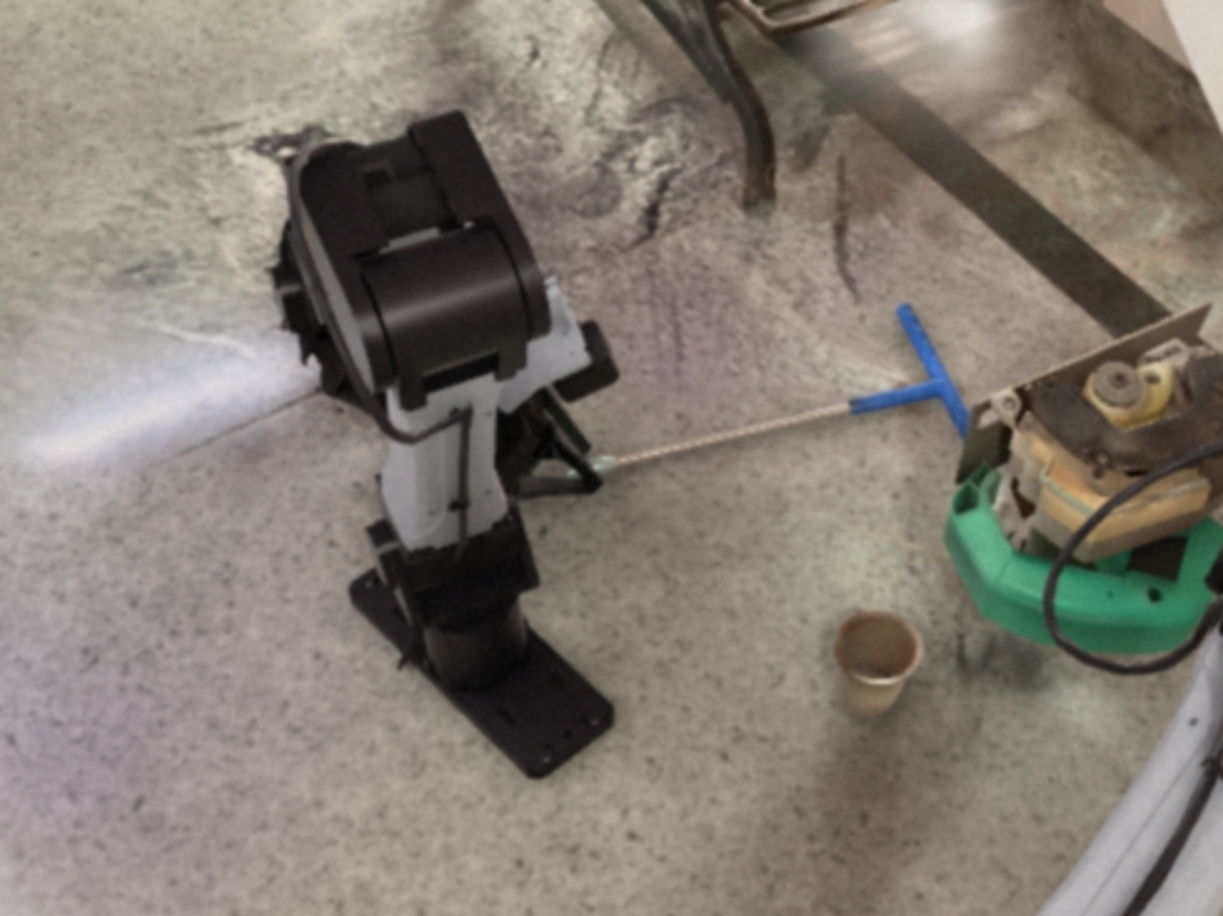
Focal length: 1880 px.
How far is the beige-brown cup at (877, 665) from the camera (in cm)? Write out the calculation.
Actual size: about 6.7 cm
Edge pixels: (875, 715), (880, 611)
Apparent size = sqrt((880 - 875)^2 + (715 - 611)^2) = 104 px
Distance = focal length * actual size / apparent size = 1880 * 6.7 / 104 = 121.1 cm
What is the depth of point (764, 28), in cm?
159.4
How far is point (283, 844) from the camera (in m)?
1.127
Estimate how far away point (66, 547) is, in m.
1.264
